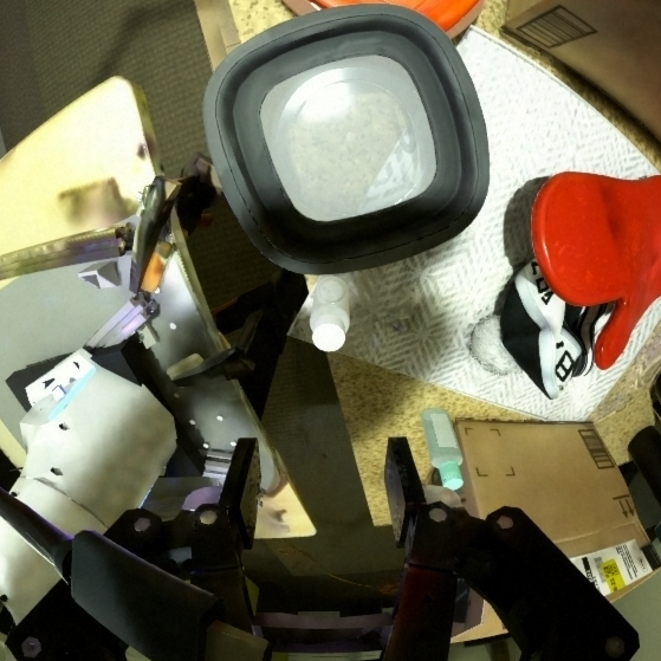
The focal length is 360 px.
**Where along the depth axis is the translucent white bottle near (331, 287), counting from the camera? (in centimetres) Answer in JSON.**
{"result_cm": 32.4}

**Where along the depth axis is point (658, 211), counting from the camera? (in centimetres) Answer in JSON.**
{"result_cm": 24.9}

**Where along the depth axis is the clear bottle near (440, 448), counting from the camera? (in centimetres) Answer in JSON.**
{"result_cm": 38.0}

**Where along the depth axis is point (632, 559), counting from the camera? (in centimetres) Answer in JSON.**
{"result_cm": 24.8}

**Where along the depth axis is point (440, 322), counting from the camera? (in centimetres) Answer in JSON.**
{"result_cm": 37.6}

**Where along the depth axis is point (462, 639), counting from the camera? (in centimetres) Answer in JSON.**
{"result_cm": 34.0}

